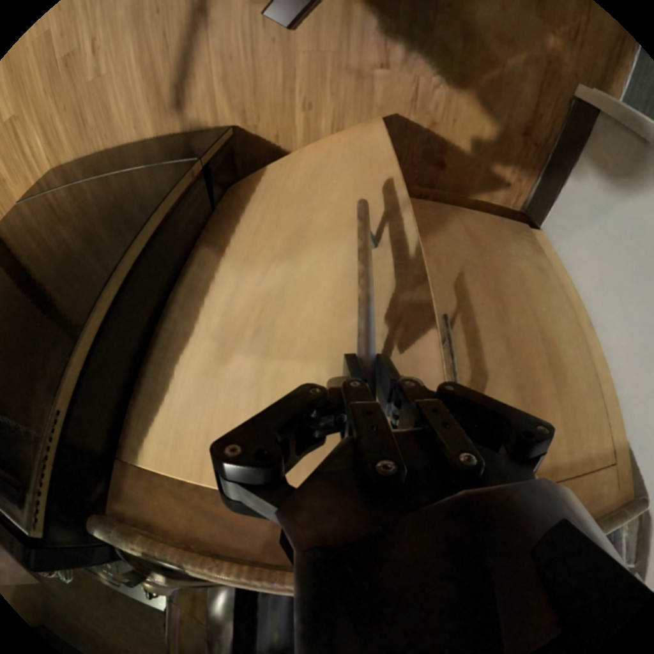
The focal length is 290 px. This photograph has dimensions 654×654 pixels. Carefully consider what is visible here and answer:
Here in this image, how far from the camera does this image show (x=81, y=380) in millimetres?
255

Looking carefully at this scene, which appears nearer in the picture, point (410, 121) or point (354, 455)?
point (354, 455)

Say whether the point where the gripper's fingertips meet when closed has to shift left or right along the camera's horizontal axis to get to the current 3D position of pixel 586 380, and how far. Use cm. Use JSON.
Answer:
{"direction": "right", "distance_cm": 46.0}

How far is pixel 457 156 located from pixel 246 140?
55.8 cm

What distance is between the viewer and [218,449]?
0.080 meters

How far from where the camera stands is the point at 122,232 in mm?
342

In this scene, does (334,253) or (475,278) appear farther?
(475,278)

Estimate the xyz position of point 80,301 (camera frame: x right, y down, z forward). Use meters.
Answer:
(-0.308, -0.032, 0.272)

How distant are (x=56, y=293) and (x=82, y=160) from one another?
2.163ft

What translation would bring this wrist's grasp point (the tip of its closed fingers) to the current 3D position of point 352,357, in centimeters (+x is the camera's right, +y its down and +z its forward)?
(-0.8, -0.8, -1.1)

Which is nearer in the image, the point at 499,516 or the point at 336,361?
the point at 499,516

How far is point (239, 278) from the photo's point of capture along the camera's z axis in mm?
351

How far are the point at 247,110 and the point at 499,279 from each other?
0.697 meters

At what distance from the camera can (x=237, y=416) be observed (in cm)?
23.2

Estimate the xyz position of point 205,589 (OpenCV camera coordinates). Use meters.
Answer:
(-0.156, 0.339, 0.243)

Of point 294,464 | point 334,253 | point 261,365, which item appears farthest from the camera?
point 334,253

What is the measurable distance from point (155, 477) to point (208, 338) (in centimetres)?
19.5

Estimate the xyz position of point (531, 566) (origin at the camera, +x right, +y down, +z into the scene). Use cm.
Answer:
(2.8, 3.3, 2.3)

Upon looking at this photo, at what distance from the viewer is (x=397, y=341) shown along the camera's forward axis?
201 millimetres

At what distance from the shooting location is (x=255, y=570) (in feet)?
0.723

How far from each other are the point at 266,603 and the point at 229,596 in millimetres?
225

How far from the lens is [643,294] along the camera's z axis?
0.310m

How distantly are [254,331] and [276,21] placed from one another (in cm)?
63.8

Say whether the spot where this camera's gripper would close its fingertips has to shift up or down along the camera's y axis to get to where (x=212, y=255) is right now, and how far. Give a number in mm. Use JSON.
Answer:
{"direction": "up", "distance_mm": 141}

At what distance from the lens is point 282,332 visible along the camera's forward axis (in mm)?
261

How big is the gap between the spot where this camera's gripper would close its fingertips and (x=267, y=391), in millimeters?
96

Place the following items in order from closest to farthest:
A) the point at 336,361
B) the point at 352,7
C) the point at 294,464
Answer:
the point at 294,464
the point at 336,361
the point at 352,7
